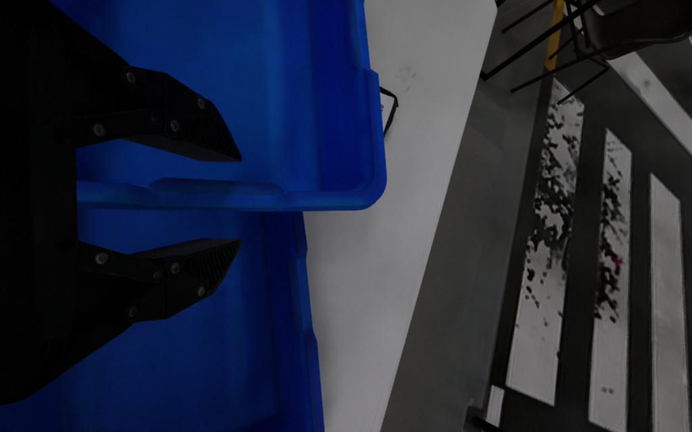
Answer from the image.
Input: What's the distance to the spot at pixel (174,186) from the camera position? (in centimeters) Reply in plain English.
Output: Seen from the camera, the spot at pixel (174,186) lies at a depth of 16.9 cm.
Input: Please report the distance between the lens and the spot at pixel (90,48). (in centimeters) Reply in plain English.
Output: From the lens, the spot at pixel (90,48) is about 8.9 cm away.
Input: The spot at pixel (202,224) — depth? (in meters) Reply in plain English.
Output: The camera sees the spot at pixel (202,224) at a depth of 0.332 m.
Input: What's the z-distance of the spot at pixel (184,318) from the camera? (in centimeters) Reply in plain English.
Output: Measured from the camera, the spot at pixel (184,318) is 30.8 cm away.
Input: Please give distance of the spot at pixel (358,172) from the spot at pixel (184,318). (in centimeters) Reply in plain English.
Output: Between the spot at pixel (358,172) and the spot at pixel (184,318), the distance is 24.2 cm.
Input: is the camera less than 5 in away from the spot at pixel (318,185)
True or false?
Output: false
